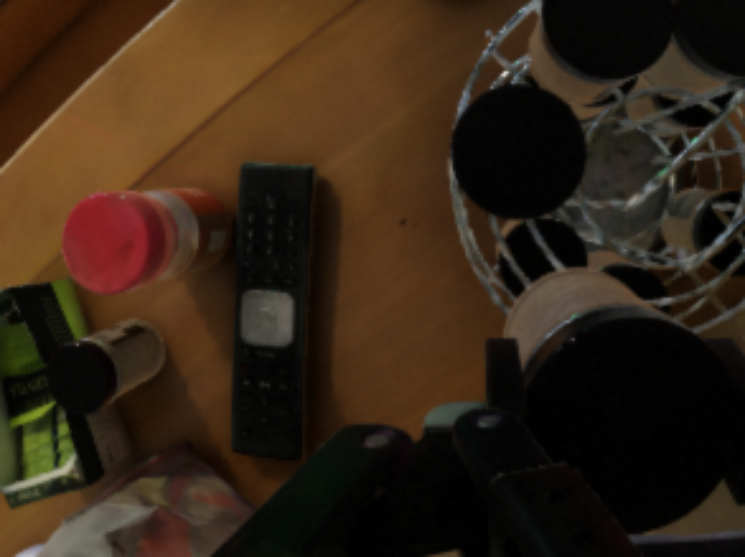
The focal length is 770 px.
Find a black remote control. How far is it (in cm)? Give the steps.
Location: (280, 420)
Endpoints: (265, 457), (278, 165)
Size in the image = √((278 - 265)² + (457 - 165)²) = 292 px
Real size ≈ 18.9 cm
Distance from the camera = focal length · real size / size in the image = 770 · 18.9 / 292 = 49.8 cm
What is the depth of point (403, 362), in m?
0.498
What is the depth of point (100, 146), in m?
0.491
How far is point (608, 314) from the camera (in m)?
0.144
